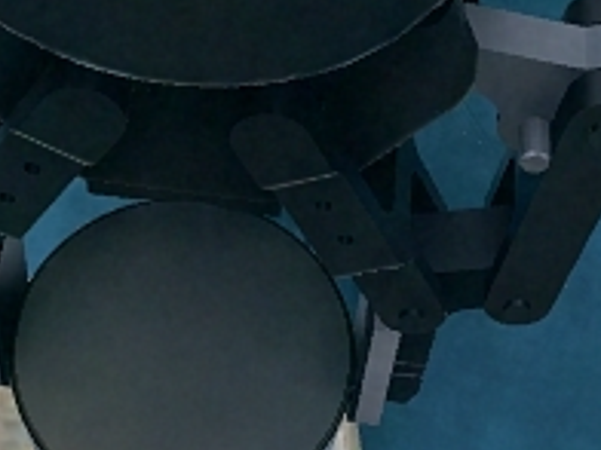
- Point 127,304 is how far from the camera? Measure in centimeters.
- roughly 28.2 centimetres
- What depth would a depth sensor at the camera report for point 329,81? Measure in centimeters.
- roughly 20.8 centimetres
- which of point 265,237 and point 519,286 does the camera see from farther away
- point 265,237
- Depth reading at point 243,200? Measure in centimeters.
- roughly 23.3 centimetres
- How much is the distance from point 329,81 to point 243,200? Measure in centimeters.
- roughly 3.3 centimetres
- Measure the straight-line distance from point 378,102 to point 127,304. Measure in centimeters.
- roughly 9.1 centimetres
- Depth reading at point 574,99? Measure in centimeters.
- roughly 20.9 centimetres
